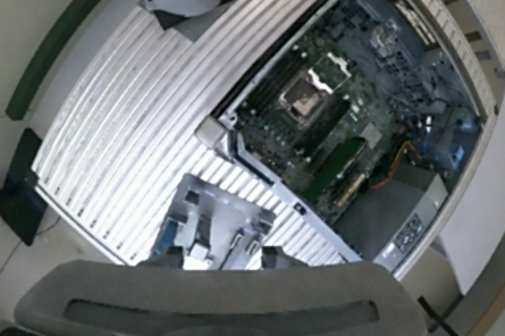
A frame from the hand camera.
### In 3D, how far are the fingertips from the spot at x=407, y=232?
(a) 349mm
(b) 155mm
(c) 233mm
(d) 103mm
(a)

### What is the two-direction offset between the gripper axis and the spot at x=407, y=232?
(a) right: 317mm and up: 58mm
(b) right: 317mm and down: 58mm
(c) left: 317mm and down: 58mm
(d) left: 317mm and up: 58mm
(b)

